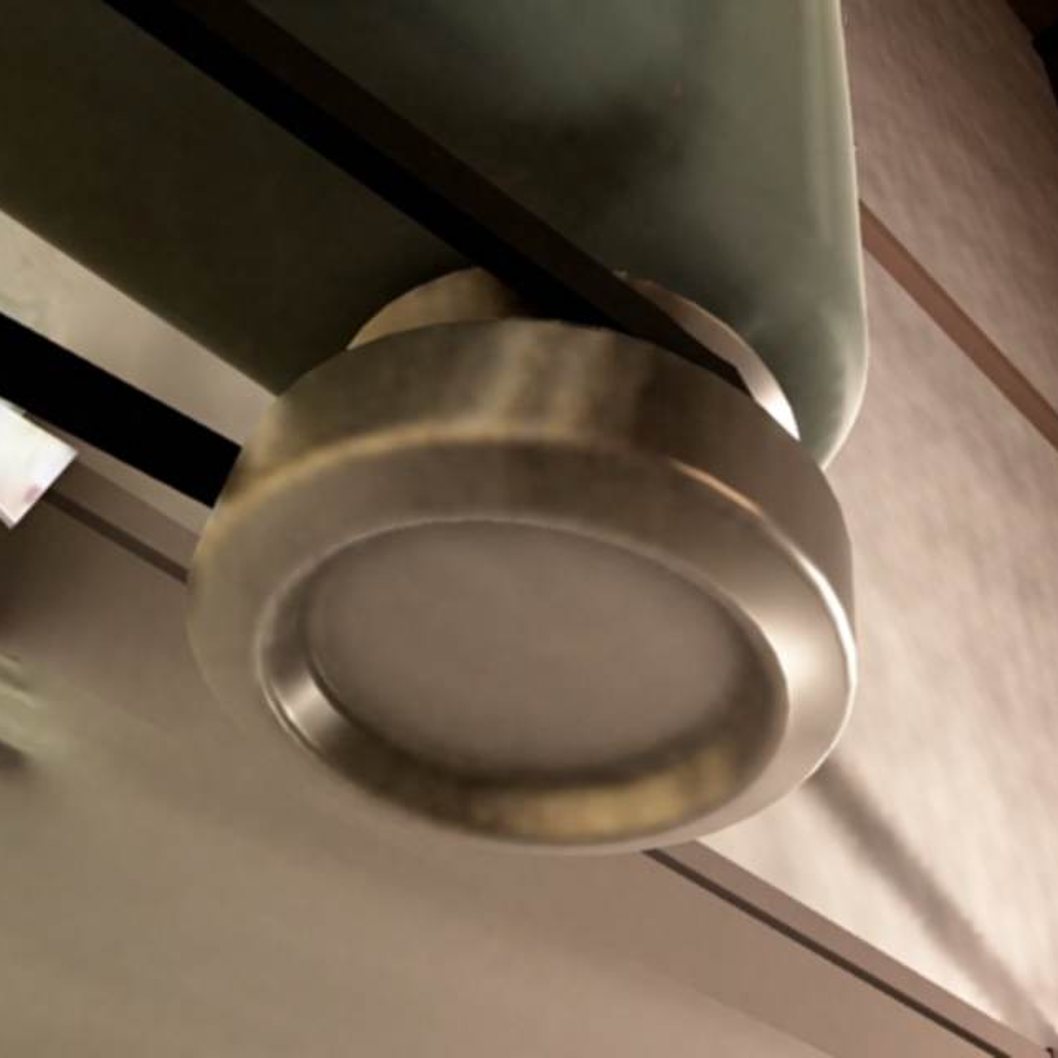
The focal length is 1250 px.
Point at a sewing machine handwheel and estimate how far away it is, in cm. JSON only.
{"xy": [643, 625], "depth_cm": 15.5}
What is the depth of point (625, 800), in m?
0.177
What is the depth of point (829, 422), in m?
0.197
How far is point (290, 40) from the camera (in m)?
0.139
